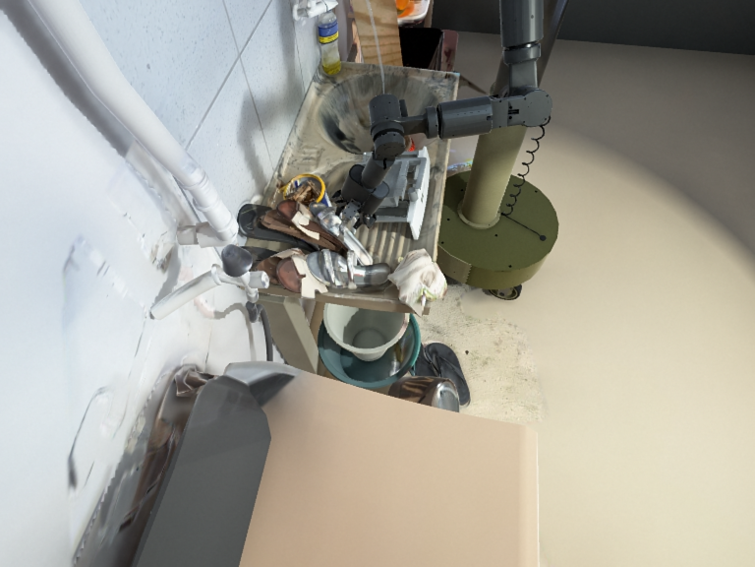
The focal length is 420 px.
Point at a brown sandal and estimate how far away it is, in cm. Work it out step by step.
Pixel: (291, 271)
Endpoints: (287, 257), (312, 299)
Size in the image = √((312 - 287)² + (299 - 257)²) = 49 px
Real size ≈ 12.0 cm
Distance from the camera = focal length × real size / size in the image = 420 × 12.0 / 49 = 102.9 cm
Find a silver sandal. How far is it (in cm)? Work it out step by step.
Pixel: (336, 228)
Endpoints: (314, 201), (372, 261)
Size in the image = √((372 - 314)² + (261 - 201)²) = 83 px
Real size ≈ 22.7 cm
Distance from the camera = focal length × real size / size in the image = 420 × 22.7 / 83 = 114.9 cm
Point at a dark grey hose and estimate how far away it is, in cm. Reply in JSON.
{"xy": [253, 317], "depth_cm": 86.0}
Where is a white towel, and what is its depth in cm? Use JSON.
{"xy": [416, 270], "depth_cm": 102.4}
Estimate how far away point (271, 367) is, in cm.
82.2
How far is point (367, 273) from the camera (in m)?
1.110
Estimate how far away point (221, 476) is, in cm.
70.2
